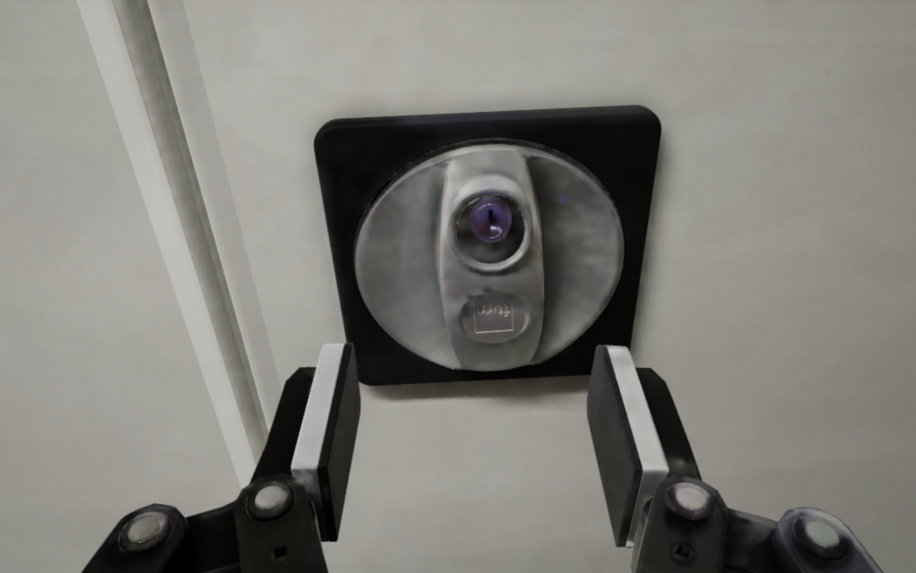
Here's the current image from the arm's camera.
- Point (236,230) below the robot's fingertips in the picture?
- no
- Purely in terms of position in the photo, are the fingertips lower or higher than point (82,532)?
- higher
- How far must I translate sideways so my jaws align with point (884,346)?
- right 13 centimetres
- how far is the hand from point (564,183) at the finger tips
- 5 centimetres
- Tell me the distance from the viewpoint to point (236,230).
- 18 centimetres
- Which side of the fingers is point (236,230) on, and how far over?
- left 6 centimetres
